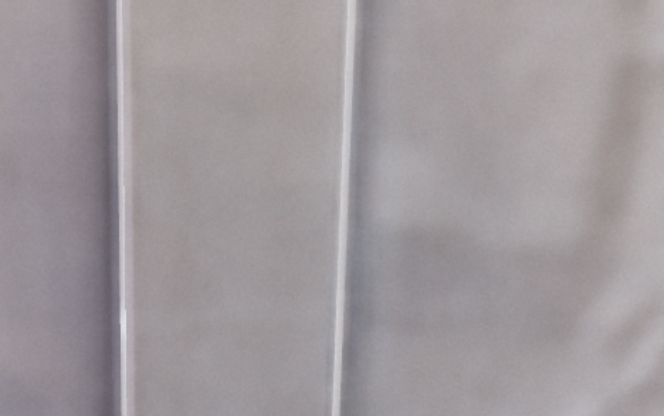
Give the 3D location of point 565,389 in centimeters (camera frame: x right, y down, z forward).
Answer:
(3.4, 2.8, 9.0)

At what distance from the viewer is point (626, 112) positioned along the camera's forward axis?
0.091 m

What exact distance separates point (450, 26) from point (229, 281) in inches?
1.90

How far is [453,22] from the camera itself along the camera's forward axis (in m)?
0.087

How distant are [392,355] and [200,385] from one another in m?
0.031

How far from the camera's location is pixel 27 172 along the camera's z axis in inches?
3.00

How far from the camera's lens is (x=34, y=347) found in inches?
2.99

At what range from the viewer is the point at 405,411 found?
0.085m

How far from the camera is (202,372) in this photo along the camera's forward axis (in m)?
0.067

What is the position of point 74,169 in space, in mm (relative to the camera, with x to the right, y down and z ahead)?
(-38, -6, 77)

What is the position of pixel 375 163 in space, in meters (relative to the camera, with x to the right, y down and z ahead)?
(0.005, -0.006, 0.085)

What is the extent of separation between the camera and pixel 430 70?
86mm

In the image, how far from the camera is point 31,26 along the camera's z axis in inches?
3.02

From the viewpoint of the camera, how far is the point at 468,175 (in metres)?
0.087

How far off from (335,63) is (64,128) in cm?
4.0
